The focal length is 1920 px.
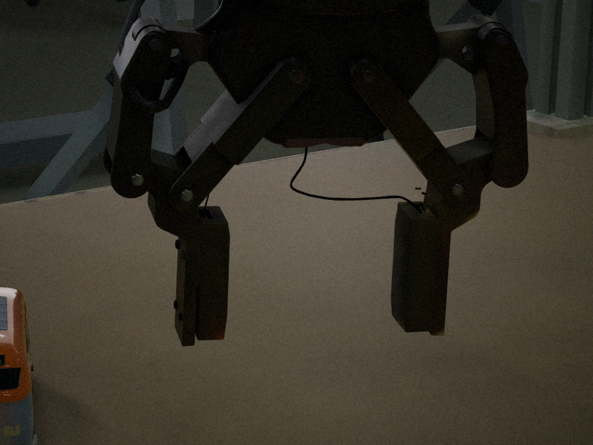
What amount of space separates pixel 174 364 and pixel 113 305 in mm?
101

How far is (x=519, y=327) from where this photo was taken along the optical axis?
1.09 m

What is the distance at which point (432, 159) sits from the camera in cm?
69.7

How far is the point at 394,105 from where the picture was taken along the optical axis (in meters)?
0.68

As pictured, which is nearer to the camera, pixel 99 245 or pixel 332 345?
pixel 332 345

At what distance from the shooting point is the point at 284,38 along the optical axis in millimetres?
674

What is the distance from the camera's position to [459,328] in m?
1.08

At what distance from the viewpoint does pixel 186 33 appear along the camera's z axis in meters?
0.67

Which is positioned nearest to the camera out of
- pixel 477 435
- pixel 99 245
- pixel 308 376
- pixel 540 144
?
pixel 477 435

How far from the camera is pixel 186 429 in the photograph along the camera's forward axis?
0.93 m

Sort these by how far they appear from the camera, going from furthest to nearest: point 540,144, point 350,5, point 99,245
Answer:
point 540,144 > point 99,245 > point 350,5

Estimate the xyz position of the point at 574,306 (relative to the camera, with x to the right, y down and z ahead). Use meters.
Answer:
(0.163, 0.049, 1.126)

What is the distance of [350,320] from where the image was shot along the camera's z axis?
1092mm

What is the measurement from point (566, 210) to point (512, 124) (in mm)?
634

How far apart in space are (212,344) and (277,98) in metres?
0.39

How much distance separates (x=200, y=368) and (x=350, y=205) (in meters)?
0.33

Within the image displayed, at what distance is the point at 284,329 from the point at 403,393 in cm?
11.0

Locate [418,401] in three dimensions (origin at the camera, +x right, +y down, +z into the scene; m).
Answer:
(0.062, 0.091, 0.977)

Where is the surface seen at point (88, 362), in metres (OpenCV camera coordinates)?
(-0.110, 0.074, 1.016)

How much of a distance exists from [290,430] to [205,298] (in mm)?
248

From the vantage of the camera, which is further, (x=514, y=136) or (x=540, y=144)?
(x=540, y=144)

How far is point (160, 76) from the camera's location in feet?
2.19

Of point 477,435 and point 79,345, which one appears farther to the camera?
point 79,345
